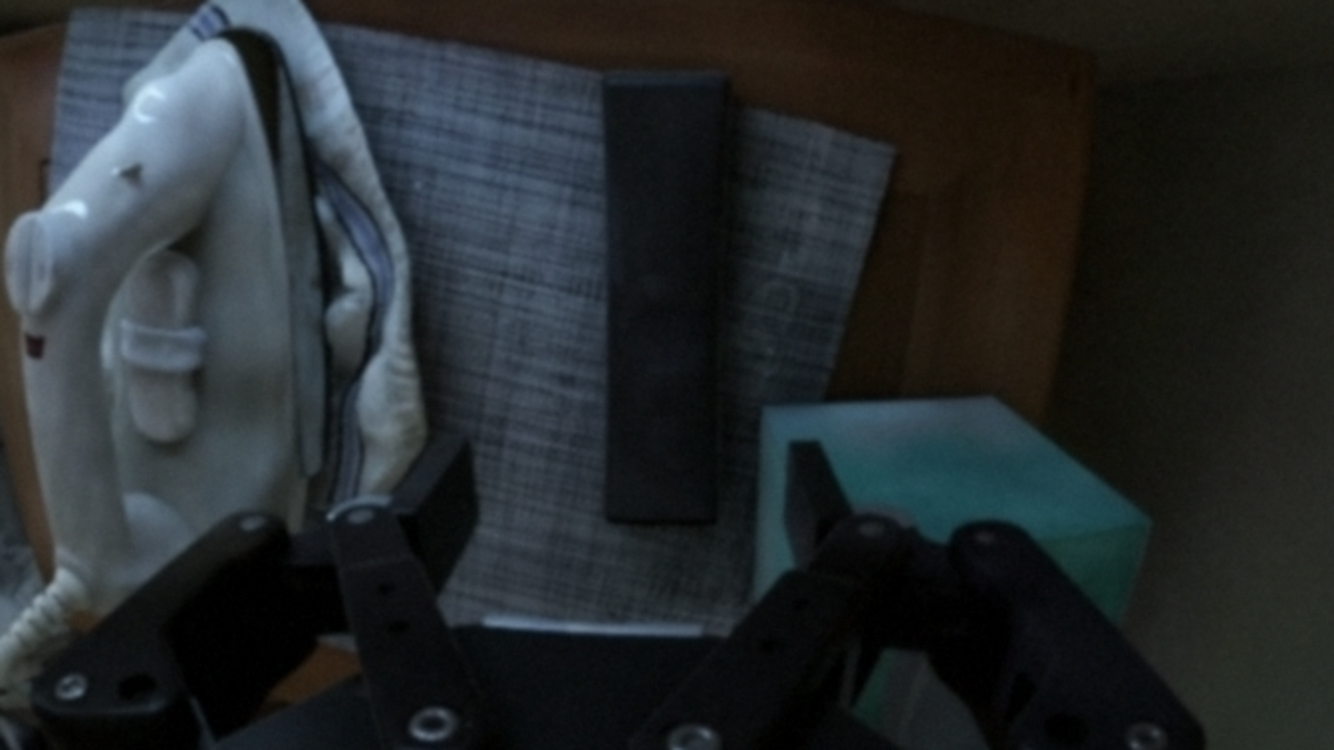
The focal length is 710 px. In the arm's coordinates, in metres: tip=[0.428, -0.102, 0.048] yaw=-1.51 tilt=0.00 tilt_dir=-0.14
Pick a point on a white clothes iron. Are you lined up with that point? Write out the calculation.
White clothes iron: at (223, 286)
Spot straight below the gripper: (647, 340)
Offset right in the picture: about -0.171 m
Offset up in the picture: about 0.028 m
Picture right, in the arm's axes = (cos(yaw), sin(yaw)) = (cos(-1.51), sin(-1.51)) = (0.061, -0.998)
Picture up, in the arm's axes = (-sin(yaw), cos(yaw)) = (0.998, 0.061)
Move = offset right * picture right + offset up * picture up = -0.171 * (0.061, -0.998) + 0.028 * (0.998, 0.061) = (0.018, 0.172) m
Goal = tip + move = (0.428, -0.102) + (0.018, 0.172) = (0.446, 0.070) m
Length of the move = sqrt(0.018^2 + 0.172^2) = 0.173 m
Lined up (within 0.02 m)? 0.173 >= 0.02, so no
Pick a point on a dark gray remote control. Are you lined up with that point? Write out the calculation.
Dark gray remote control: at (681, 364)
Spot straight below the gripper: (647, 340)
Offset right in the picture: about 0.013 m
Offset up in the picture: about -0.010 m
Picture right, in the arm's axes = (cos(yaw), sin(yaw)) = (cos(-1.51), sin(-1.51)) = (0.061, -0.998)
Picture up, in the arm's axes = (-sin(yaw), cos(yaw)) = (0.998, 0.061)
Move = offset right * picture right + offset up * picture up = 0.013 * (0.061, -0.998) + (-0.010) * (0.998, 0.061) = (-0.009, -0.014) m
Goal = tip + move = (0.428, -0.102) + (-0.009, -0.014) = (0.419, -0.116) m
Length of the move = sqrt((-0.009)^2 + (-0.014)^2) = 0.017 m
Lined up (within 0.02 m)? 0.017 < 0.02, so yes
